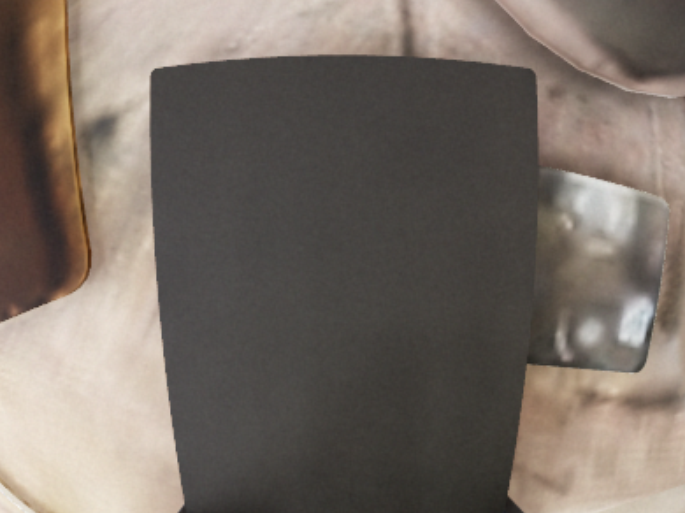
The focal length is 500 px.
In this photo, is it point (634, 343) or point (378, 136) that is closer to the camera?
point (378, 136)

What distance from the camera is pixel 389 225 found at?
8.8cm

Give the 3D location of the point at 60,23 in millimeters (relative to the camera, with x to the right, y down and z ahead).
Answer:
(-70, -64, 105)

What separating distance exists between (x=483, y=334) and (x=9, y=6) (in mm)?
144

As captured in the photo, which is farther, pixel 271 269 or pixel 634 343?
pixel 634 343

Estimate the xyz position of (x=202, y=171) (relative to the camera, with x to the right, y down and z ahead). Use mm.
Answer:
(-25, -16, 87)

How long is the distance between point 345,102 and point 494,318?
0.048 meters

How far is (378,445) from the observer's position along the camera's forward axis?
0.298 ft

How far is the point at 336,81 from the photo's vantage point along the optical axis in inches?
3.41

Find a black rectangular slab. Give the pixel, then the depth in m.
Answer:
[285, 404], 0.090 m

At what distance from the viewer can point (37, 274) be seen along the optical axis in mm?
109

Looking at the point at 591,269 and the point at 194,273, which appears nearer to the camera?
the point at 194,273

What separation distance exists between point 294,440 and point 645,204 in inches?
3.94

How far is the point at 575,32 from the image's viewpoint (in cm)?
9.8

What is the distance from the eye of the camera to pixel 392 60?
0.087 meters

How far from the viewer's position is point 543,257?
0.107 m

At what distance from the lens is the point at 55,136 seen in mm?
107

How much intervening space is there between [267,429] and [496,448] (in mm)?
47
